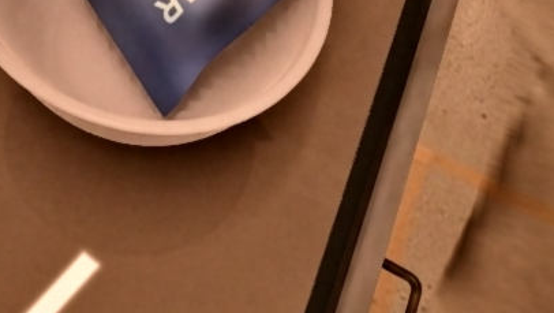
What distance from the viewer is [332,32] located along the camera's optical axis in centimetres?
34.7

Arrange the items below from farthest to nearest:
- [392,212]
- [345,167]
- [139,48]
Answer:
[392,212] > [345,167] > [139,48]

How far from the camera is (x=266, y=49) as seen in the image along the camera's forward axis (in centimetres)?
29.3

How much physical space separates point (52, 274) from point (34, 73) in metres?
0.077

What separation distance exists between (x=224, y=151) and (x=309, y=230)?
50 millimetres

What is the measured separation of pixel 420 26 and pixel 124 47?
0.290 meters

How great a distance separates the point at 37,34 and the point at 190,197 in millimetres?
90

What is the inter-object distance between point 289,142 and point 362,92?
4.6 centimetres

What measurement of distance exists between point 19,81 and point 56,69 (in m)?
0.067

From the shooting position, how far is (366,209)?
44.6 cm

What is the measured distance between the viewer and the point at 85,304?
0.875ft

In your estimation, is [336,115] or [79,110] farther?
[336,115]

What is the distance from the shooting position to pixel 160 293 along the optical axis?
0.275 meters

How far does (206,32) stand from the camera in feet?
0.897

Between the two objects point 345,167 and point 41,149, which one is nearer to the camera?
point 41,149

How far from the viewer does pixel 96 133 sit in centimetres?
24.9

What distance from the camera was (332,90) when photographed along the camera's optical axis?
0.333 m

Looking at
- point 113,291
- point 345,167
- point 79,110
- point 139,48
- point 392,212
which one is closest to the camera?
point 79,110

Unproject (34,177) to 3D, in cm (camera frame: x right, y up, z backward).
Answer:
(-9.8, -0.8, -28.2)

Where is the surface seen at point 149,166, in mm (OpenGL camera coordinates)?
(-54, -4, -296)

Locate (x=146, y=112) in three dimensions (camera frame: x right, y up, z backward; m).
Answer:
(-0.054, 0.018, -0.295)

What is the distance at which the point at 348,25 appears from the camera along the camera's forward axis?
351 mm
